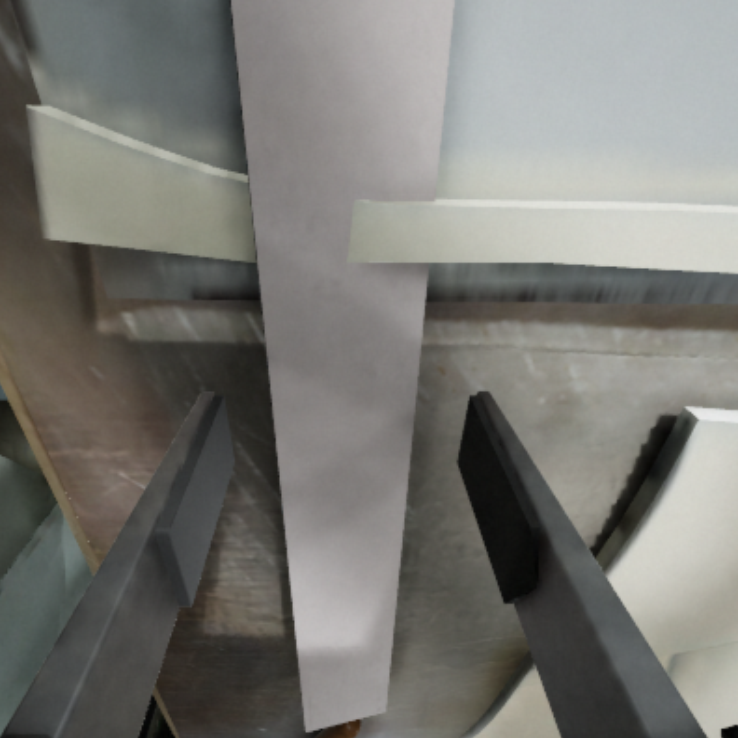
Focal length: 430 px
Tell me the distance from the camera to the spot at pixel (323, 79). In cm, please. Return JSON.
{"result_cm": 9.3}

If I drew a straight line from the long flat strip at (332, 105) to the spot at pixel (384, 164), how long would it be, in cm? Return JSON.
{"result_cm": 1.8}

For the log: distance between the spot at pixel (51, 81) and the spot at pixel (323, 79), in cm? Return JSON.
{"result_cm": 6.6}

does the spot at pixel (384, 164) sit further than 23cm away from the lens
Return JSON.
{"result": false}

